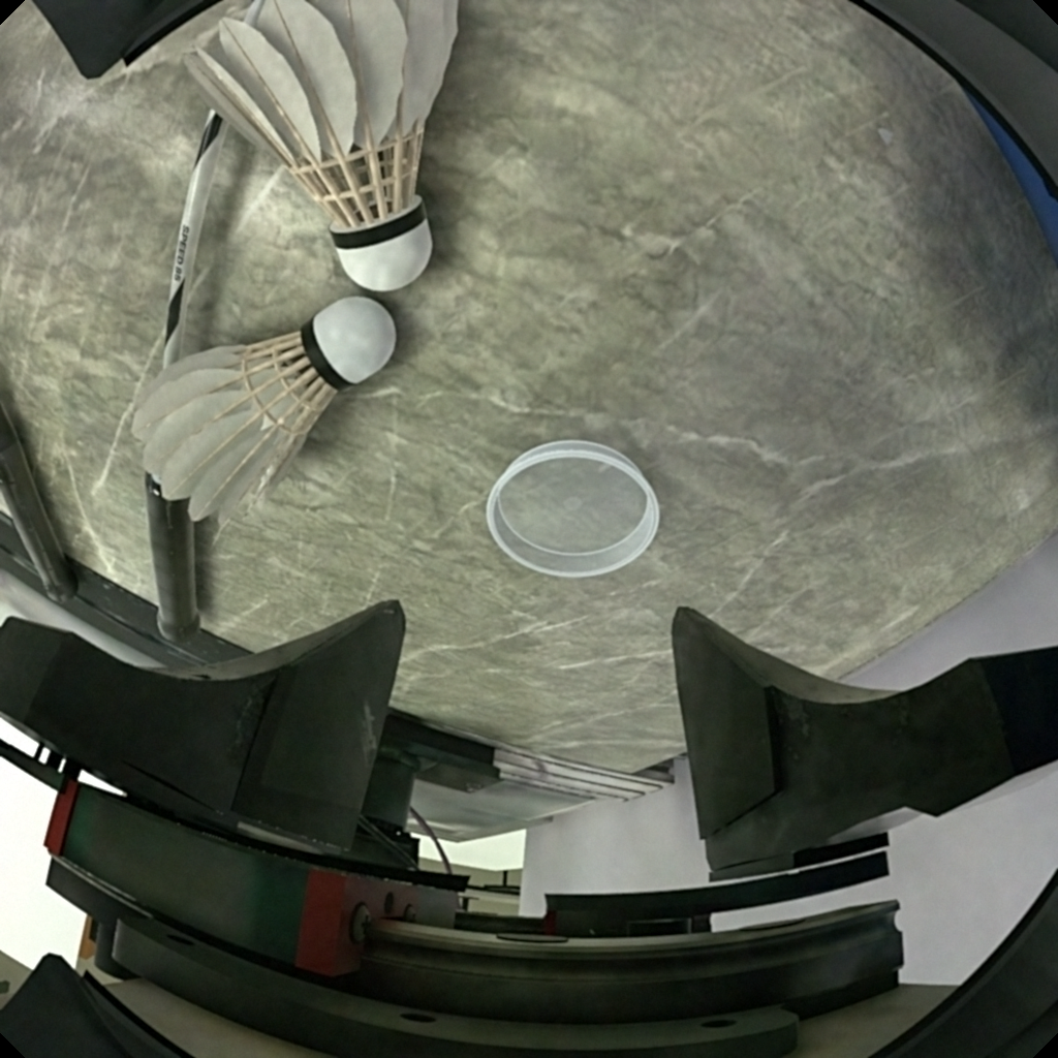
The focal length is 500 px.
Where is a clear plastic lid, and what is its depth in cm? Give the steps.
Position in the image: (565, 484)
Endpoints: (486, 508), (658, 508)
Apparent size = 658 - 486 = 172 px
True size ~ 6.6 cm
Depth = focal length * true size / apparent size = 500 * 6.6 / 172 = 19.2 cm
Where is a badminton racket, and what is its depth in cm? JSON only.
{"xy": [37, 538], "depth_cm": 23.0}
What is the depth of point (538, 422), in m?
0.178
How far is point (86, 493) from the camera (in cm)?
22.4
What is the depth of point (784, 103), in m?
0.091
